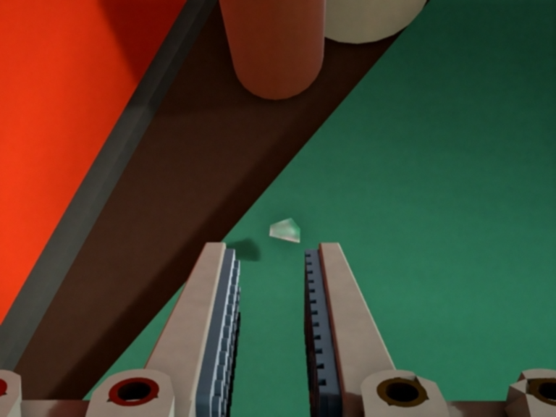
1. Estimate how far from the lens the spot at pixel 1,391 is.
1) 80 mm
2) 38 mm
1
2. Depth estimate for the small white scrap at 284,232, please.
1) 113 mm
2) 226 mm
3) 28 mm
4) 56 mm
2
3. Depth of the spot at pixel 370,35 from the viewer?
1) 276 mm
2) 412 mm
1
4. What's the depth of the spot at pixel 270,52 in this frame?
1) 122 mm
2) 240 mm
2
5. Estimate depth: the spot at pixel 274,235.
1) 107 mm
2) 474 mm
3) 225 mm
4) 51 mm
3
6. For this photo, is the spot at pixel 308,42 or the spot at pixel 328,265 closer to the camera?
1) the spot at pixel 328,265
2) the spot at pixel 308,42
1
